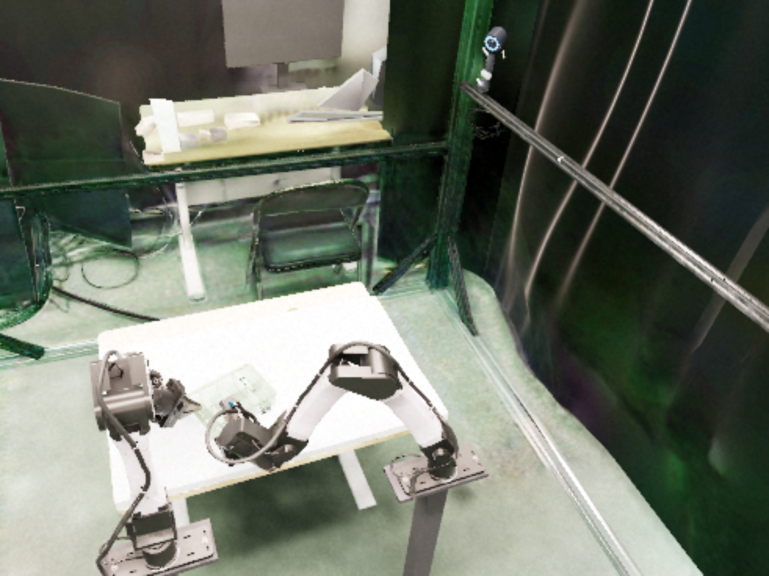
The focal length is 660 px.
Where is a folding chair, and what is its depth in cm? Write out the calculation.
Location: (277, 219)
Endpoints: (252, 234), (361, 244)
Span in the image = √((361 - 252)² + (244 - 234)²) = 109 px
True span ≈ 42.9 cm
Distance from the camera = focal length · true span / span in the image = 660 · 42.9 / 109 = 259.8 cm
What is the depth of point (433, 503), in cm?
153.5
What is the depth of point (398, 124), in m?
2.69
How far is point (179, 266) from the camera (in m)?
3.10
